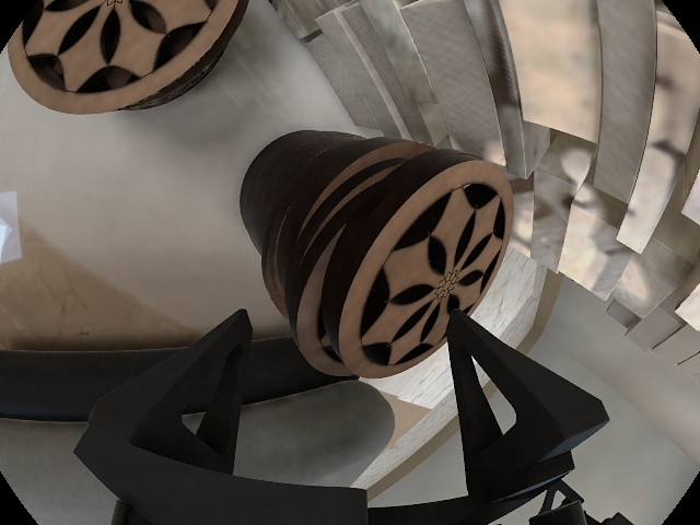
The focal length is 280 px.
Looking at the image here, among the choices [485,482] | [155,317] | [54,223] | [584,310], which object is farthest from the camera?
[584,310]

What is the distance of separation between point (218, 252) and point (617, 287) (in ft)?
1.178

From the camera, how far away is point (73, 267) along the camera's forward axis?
0.546 feet

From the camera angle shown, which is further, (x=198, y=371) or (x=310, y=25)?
(x=310, y=25)

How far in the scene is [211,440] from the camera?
85mm

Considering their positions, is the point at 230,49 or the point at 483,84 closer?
the point at 483,84

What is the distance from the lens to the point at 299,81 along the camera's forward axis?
0.212 m

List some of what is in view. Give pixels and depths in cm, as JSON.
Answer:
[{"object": "wooden block", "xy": [626, 115], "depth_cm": 5.6}]

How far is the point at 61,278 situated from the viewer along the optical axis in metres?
0.161

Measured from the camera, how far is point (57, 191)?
0.133m

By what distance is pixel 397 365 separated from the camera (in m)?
0.162

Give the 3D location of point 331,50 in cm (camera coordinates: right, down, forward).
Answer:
(-1.4, -16.7, 17.8)

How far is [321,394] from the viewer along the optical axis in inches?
9.47

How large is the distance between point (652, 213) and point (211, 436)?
0.699 ft

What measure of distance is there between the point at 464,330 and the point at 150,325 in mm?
294

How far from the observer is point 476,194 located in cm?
13.7

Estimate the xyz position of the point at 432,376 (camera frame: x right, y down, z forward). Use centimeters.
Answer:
(26.4, 36.6, 82.2)

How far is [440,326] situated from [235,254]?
0.663 feet
